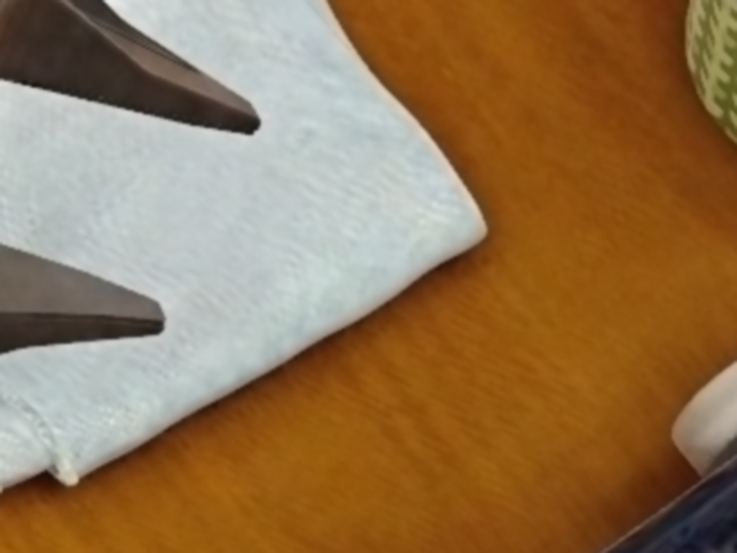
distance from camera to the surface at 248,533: 32.9in
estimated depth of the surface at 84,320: 29.7in
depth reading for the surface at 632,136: 34.4in
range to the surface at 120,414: 32.8in
